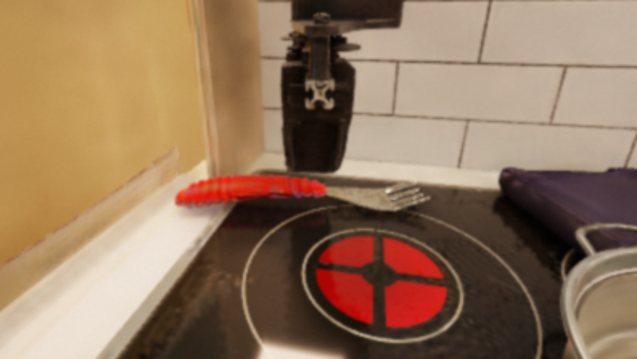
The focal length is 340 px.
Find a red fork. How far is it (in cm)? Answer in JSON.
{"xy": [245, 189], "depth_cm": 17.6}
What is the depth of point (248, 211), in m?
0.180
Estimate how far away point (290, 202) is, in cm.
18.9
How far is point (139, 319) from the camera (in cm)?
11.5
